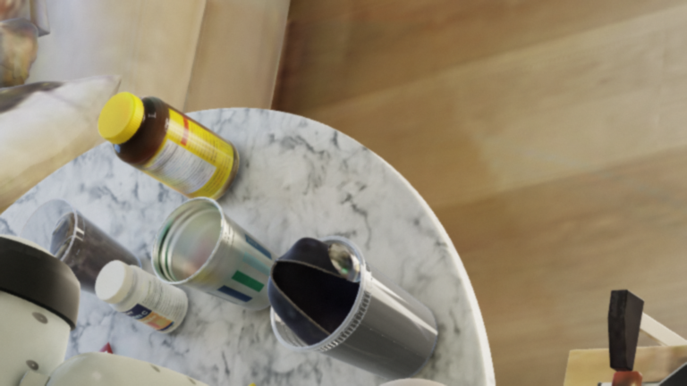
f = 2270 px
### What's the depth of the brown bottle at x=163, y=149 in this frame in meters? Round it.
2.4 m from the camera.

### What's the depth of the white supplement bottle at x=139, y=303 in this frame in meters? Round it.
2.4 m from the camera.

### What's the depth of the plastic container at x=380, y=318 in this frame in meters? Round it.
2.1 m from the camera.

